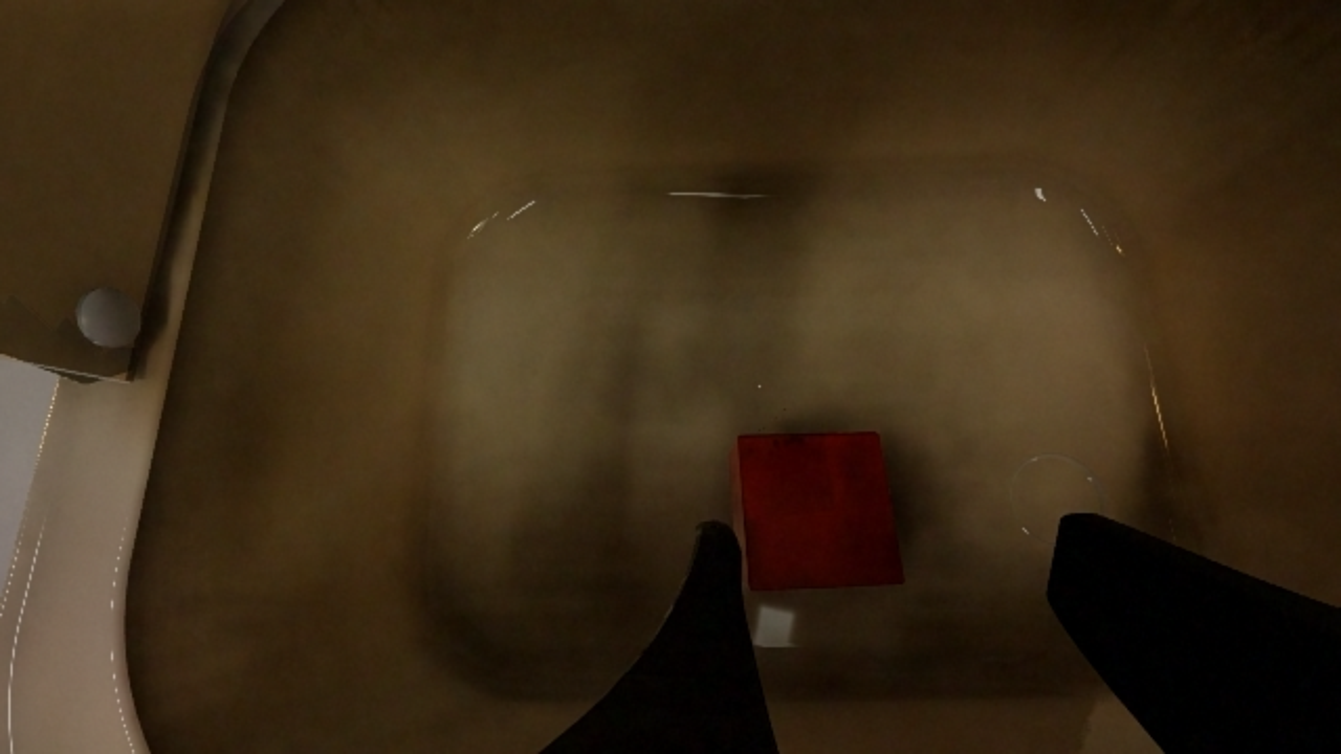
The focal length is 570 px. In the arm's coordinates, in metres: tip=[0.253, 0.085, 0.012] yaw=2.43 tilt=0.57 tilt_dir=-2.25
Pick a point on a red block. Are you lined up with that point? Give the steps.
Red block: at (795, 497)
Going straight down, the gripper lands at: (818, 544)
Offset right in the picture ≈ -0.007 m
Offset up in the picture ≈ 0.015 m
Picture right, in the arm's axes = (cos(yaw), sin(yaw)) = (cos(2.43), sin(2.43)) = (-0.757, 0.653)
Picture up, in the arm's axes = (-sin(yaw), cos(yaw)) = (-0.653, -0.757)
Move = offset right · picture right + offset up · picture up = -0.007 · (-0.757, 0.653) + 0.015 · (-0.653, -0.757) = (-0.004, -0.016) m
Target = tip + move = (0.253, 0.085) + (-0.004, -0.016) = (0.249, 0.069) m
Distance to move = √((-0.004)² + (-0.016)²) = 0.016 m
Lined up (within 0.02 m)? 0.016 < 0.02, so yes
